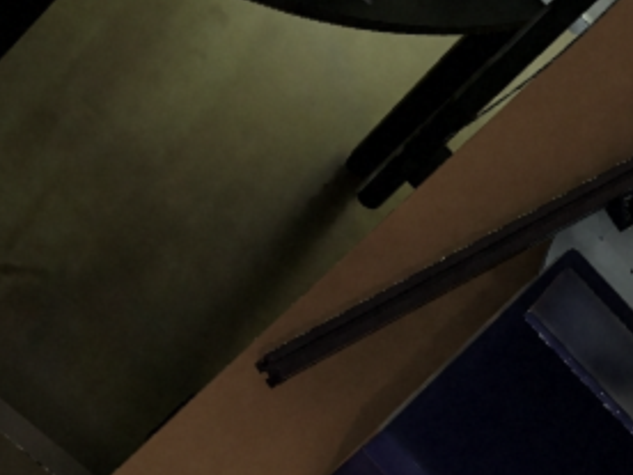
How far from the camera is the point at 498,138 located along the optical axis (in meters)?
4.875

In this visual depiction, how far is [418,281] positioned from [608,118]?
0.330 meters

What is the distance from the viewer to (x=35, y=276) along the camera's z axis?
572.6 cm

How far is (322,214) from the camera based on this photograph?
594.9 centimetres

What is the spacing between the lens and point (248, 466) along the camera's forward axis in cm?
457.6

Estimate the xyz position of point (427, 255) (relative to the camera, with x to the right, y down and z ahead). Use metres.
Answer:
(0.096, 0.016, 4.774)

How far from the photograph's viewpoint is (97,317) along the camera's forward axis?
5740 mm

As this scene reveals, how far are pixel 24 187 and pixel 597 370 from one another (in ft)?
4.694

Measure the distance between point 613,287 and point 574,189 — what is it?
93 millimetres

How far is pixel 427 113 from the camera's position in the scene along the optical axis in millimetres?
5880

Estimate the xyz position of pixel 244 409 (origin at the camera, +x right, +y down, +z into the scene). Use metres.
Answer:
(-0.060, 0.143, 4.602)

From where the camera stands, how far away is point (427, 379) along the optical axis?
467.7 centimetres

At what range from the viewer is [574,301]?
15.013ft

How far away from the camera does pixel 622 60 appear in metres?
4.990

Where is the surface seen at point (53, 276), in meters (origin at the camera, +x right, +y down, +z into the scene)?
(-0.272, 0.040, 5.738)

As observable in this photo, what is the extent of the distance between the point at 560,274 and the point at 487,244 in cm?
15.7
